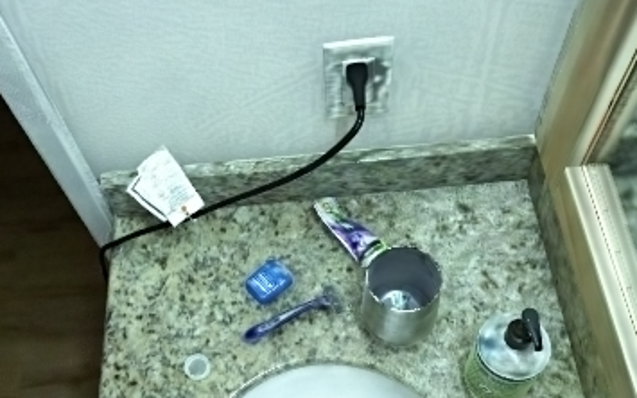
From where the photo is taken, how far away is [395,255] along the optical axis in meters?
0.788

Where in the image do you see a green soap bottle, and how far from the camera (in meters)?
(492, 379), 0.709 meters

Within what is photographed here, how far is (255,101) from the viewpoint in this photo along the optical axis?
2.602 ft

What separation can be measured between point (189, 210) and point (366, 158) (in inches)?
9.01

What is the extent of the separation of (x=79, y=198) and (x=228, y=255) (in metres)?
0.217

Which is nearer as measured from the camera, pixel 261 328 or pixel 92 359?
pixel 261 328

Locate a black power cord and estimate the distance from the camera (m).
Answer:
(359, 81), 0.735 m

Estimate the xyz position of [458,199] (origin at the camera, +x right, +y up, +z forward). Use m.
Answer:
(0.178, -0.003, 0.928)

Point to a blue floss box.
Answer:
[259, 285]

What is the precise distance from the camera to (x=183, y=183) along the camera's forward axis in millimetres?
829

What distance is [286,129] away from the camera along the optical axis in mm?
841

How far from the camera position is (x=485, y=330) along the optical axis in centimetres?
70.2

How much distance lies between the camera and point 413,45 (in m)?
0.744

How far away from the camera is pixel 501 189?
93.4 centimetres

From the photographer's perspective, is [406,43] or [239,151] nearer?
[406,43]

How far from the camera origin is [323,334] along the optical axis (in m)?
0.833

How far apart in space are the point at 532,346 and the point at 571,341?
0.153 m

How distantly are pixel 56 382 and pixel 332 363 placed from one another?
3.710ft

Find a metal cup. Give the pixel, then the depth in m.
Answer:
(402, 268), 0.817 m

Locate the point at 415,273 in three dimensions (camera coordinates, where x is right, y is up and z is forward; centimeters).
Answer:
(11.0, -8.7, 81.9)
